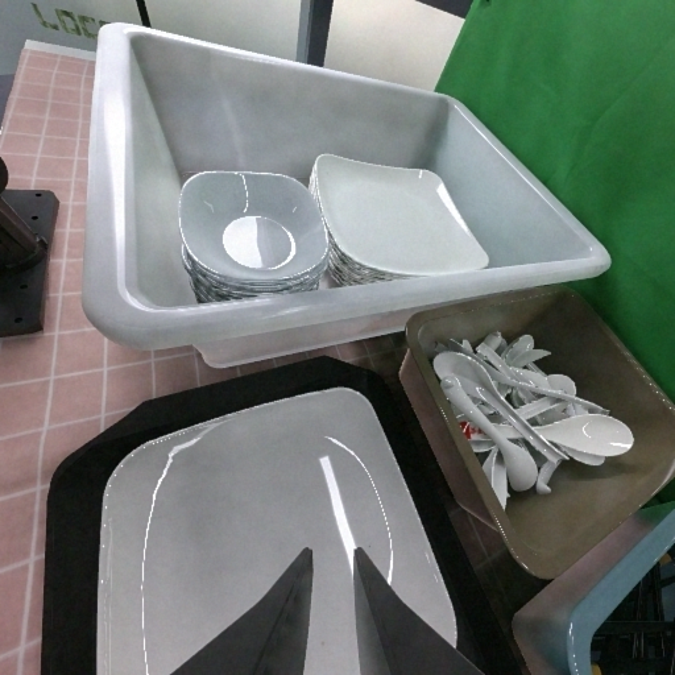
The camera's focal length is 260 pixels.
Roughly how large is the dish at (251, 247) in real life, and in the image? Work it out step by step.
True size ≈ 12.7 cm
Edge pixels: (179, 227), (326, 227)
Size in the image = 326 − 179 = 147 px
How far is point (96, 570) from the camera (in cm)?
19.1
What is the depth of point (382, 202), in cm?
41.4
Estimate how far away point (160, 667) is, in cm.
17.3
